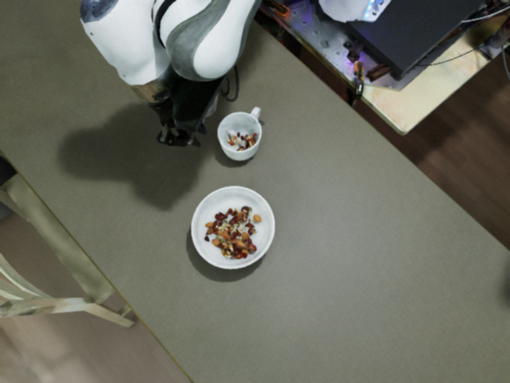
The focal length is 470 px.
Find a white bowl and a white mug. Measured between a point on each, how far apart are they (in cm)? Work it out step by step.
White bowl: pixel (237, 195), depth ≈ 96.3 cm
White mug: pixel (244, 123), depth ≈ 101.7 cm
Gap in the image plane ≈ 15.5 cm
Depth gap = 101.7 - 96.3 = 5.4 cm
Total distance = √(gap in the image plane² + depth gap²) = √(15.5² + 5.4²) = 16.4 cm
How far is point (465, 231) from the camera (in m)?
0.982
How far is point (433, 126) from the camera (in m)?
2.048
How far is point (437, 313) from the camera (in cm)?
93.3
